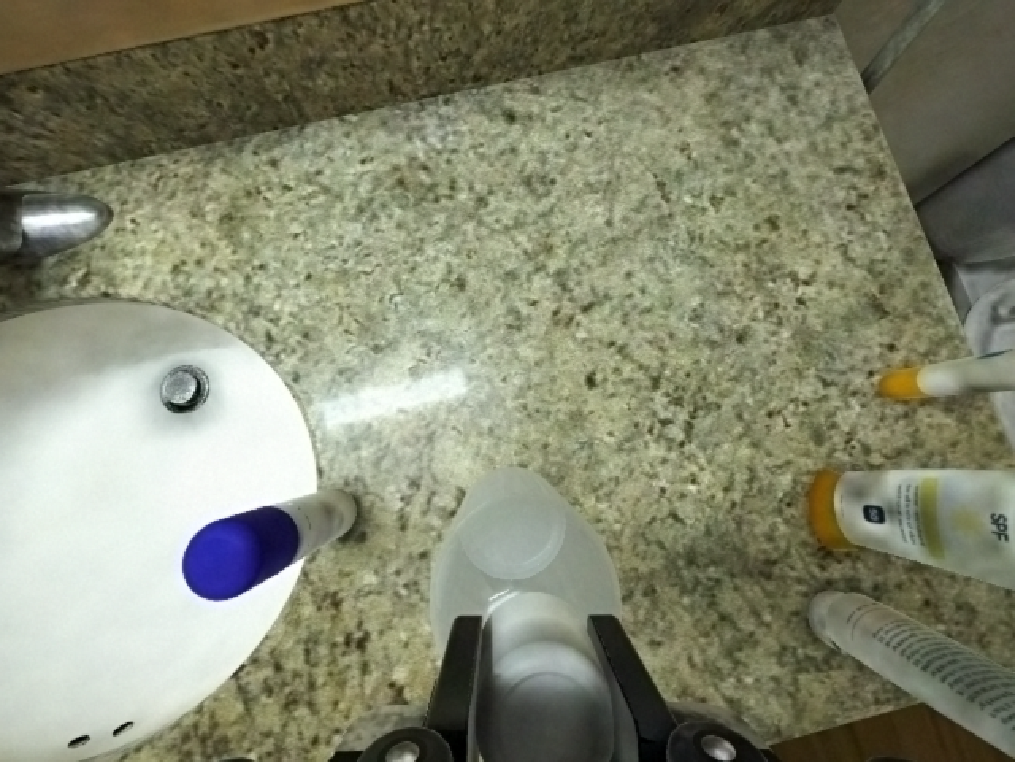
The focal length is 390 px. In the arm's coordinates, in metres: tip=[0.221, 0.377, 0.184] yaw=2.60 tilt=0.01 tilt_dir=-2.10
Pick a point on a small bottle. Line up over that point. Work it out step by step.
Small bottle: at (316, 521)
Where the gripper would land: (519, 527)
Error right in the image ≈ -0.119 m
Error up in the image ≈ 0.003 m
Image right, in the arm's axes = (cos(yaw), sin(yaw)) = (cos(2.60), sin(2.60)) = (-0.857, 0.516)
Image up, in the arm's axes = (-sin(yaw), cos(yaw)) = (-0.516, -0.857)
Move = error right * image right + error up * image up = -0.119 * (-0.857, 0.516) + 0.003 * (-0.516, -0.857) = (0.100, -0.064) m
Goal = tip + move = (0.221, 0.377) + (0.100, -0.064) = (0.321, 0.313) m
Length of the move = sqrt(0.100^2 + (-0.064)^2) = 0.119 m
Lined up before moving (within 0.02 m)? 0.119 >= 0.02, so no
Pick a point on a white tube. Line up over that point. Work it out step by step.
White tube: at (982, 369)
Where the gripper would land: (519, 527)
Error right in the image ≈ 0.281 m
Error up in the image ≈ 0.091 m
Image right, in the arm's axes = (cos(yaw), sin(yaw)) = (cos(2.60), sin(2.60)) = (-0.857, 0.516)
Image up, in the arm's axes = (-sin(yaw), cos(yaw)) = (-0.516, -0.857)
Move = error right * image right + error up * image up = 0.281 * (-0.857, 0.516) + 0.091 * (-0.516, -0.857) = (-0.288, 0.067) m
Goal = tip + move = (0.221, 0.377) + (-0.288, 0.067) = (-0.067, 0.444) m
Length of the move = sqrt((-0.288)^2 + 0.067^2) = 0.296 m
Lined up before moving (within 0.02 m)? 0.296 >= 0.02, so no
